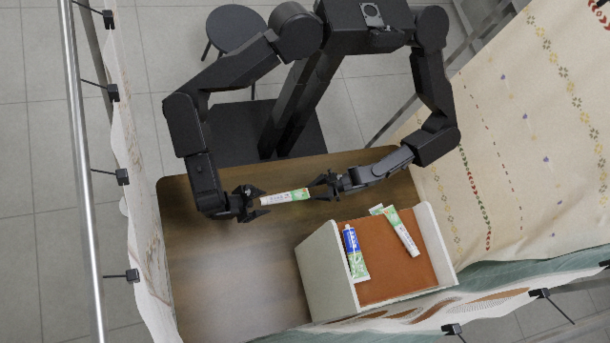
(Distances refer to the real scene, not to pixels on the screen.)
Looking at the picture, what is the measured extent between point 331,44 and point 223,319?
0.914 m

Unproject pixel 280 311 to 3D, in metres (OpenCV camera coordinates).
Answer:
(-0.082, 0.469, 1.462)

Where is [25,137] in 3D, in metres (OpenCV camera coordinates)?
(-1.386, -0.168, 2.158)

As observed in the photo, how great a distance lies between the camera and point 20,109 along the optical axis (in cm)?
220.3

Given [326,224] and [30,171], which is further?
[30,171]

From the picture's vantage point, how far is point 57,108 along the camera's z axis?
225.7 cm

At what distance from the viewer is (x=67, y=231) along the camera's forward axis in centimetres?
205.4

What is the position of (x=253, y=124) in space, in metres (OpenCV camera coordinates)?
(-0.270, -0.245, 2.264)

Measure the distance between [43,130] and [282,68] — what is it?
4.497ft

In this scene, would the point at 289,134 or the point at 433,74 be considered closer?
the point at 433,74

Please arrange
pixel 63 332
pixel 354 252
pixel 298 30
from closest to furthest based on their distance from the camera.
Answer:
pixel 298 30
pixel 354 252
pixel 63 332

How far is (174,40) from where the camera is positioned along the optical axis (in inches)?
102.35

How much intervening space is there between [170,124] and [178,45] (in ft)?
5.369

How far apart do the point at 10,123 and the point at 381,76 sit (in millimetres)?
2165

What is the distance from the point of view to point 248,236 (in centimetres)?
152.6

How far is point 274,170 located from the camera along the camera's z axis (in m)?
1.649

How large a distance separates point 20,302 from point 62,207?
0.449m

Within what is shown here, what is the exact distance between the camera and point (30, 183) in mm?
2086

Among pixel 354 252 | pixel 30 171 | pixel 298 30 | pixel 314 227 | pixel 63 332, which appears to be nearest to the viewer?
pixel 298 30

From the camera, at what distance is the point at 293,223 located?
1.589m

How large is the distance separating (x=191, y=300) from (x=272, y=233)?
13.78 inches

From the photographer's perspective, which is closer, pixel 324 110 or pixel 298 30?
pixel 298 30

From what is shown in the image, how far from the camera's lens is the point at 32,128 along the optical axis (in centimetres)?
218.5
